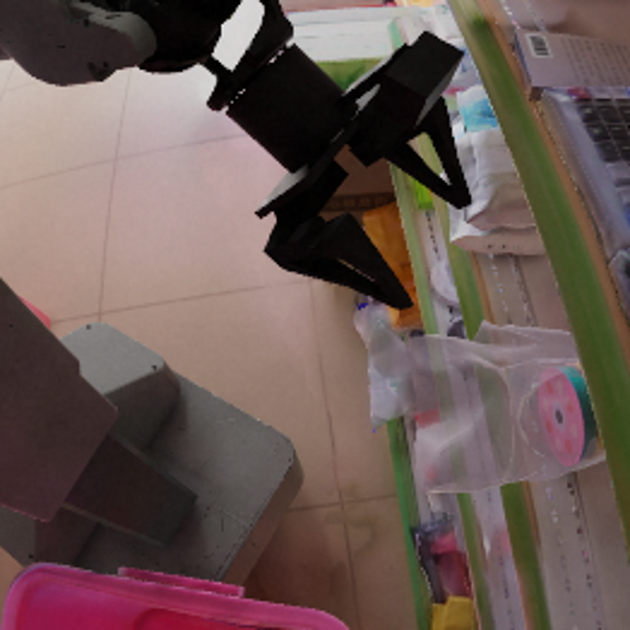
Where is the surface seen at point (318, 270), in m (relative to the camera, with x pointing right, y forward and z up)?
(0.002, 0.345, 0.026)

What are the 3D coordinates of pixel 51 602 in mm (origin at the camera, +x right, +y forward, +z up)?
(-322, 598, -332)

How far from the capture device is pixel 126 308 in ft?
5.21

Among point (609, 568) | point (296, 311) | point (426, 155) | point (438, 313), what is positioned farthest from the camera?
point (296, 311)

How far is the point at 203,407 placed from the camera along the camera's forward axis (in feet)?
3.80

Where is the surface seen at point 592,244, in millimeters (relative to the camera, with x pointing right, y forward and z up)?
(182, 359, 50)

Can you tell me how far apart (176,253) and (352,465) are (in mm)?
786

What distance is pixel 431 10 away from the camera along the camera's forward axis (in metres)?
0.92

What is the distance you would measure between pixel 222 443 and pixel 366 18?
0.94 metres

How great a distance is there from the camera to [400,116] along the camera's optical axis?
259mm

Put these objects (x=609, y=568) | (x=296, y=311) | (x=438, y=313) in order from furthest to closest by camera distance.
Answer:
(x=296, y=311) > (x=438, y=313) > (x=609, y=568)

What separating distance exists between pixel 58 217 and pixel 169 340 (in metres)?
0.64

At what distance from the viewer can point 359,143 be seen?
1.051ft

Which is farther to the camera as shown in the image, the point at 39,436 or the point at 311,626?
the point at 39,436

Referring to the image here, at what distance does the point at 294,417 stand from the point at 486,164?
919mm

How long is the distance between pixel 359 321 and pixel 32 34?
1089 mm

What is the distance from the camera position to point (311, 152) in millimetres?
316

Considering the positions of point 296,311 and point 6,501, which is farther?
point 296,311

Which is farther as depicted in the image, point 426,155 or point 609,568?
point 426,155

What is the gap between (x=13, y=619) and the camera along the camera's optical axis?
21.08 inches

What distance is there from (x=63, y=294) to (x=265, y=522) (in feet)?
3.14

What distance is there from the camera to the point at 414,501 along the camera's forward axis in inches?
44.02

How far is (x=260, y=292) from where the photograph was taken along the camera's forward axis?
157.7 centimetres
